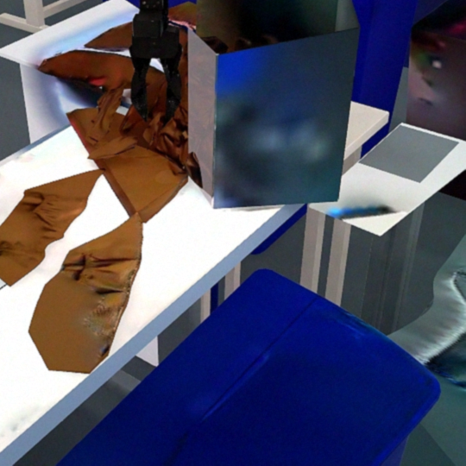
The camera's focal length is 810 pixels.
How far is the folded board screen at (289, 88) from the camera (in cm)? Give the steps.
True size ≈ 26.6 cm
Opposite edges: (188, 88), (352, 88)
Apparent size = 352 - 188 = 164 px
Depth = focal length × true size / apparent size = 810 × 26.6 / 164 = 131.4 cm
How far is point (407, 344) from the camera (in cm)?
139.0
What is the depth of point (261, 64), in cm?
123.2
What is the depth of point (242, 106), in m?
1.257
